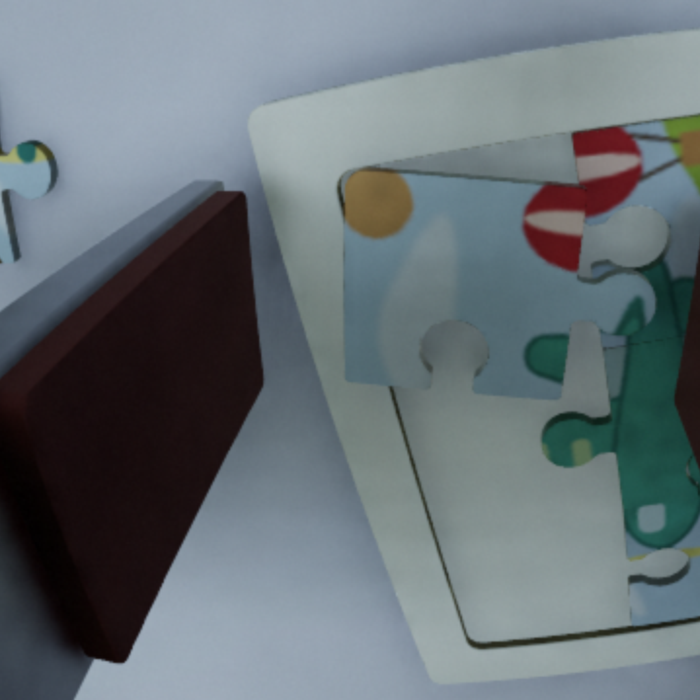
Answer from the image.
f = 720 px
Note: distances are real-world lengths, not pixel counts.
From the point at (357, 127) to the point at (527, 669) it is 99 mm.
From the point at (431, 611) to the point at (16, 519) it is 90 mm.
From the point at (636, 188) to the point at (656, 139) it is 6 mm.
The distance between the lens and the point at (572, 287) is 83 mm.
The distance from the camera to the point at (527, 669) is 122 mm.
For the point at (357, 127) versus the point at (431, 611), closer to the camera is the point at (357, 127).
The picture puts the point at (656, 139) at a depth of 75 mm.
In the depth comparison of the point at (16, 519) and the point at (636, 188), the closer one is the point at (16, 519).
